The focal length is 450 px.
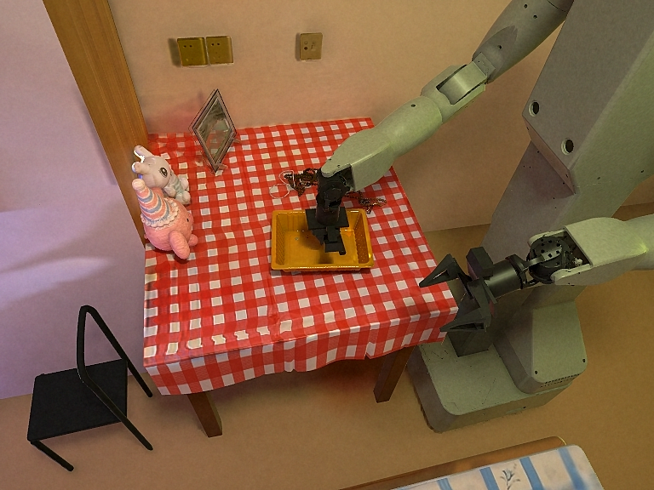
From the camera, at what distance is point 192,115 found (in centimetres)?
149.2

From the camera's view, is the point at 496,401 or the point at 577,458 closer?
the point at 577,458

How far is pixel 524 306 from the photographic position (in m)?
1.504

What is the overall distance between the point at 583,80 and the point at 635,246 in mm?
299

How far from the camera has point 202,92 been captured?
4.709 feet

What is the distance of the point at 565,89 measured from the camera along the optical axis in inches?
32.62

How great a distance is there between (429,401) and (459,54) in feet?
3.944

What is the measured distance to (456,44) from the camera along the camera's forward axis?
1.493 m

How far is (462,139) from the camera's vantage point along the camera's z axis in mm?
1836

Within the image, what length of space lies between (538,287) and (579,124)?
0.780 m

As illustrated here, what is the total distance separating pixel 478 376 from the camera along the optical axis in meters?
1.570

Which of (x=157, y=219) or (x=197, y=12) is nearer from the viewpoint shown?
(x=157, y=219)

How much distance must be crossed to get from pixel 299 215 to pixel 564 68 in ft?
2.328

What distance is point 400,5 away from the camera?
1352 millimetres

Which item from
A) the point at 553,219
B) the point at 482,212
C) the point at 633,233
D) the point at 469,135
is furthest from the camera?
the point at 482,212

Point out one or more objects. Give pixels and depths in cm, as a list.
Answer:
- black seat (78, 391): 136.3 cm
- pink plush pig (163, 230): 112.3 cm

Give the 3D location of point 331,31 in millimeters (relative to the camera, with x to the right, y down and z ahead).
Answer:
(14, -646, 1368)

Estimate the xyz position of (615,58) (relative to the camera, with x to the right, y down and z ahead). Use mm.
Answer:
(456, -296, 717)
